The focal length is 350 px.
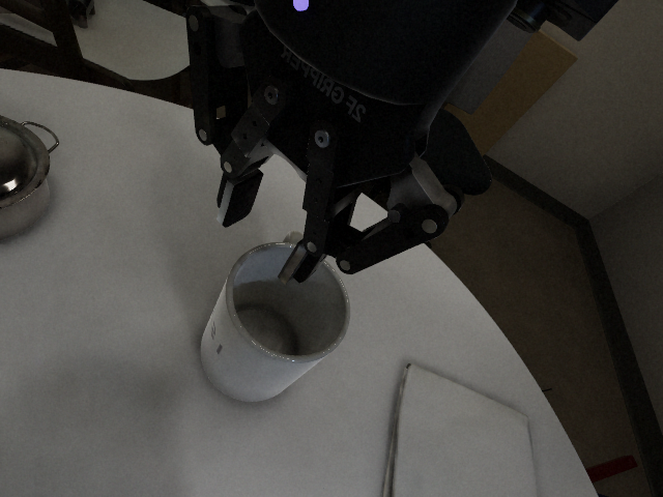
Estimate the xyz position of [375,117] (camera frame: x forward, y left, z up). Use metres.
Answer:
(0.121, -0.015, 0.045)

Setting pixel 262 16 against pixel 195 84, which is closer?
pixel 262 16

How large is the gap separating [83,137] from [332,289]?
0.284 m

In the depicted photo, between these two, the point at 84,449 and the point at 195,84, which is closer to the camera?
the point at 195,84

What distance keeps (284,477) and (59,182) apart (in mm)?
298

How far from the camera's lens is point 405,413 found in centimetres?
30.6

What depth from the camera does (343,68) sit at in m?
0.095

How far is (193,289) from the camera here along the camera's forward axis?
0.298 metres

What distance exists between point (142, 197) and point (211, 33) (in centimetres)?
22.5

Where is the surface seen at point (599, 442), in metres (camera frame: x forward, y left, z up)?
(1.427, -1.076, -0.781)

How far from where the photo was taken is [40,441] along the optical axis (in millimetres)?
208

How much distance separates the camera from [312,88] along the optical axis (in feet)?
0.425

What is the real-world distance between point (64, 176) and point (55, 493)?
239 mm

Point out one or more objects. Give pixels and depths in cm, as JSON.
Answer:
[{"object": "white mug", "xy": [259, 354], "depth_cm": 19.7}]

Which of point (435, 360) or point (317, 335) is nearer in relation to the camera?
point (317, 335)

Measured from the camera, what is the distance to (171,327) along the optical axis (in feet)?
0.899

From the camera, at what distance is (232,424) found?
0.837 ft

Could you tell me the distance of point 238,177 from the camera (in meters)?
0.187
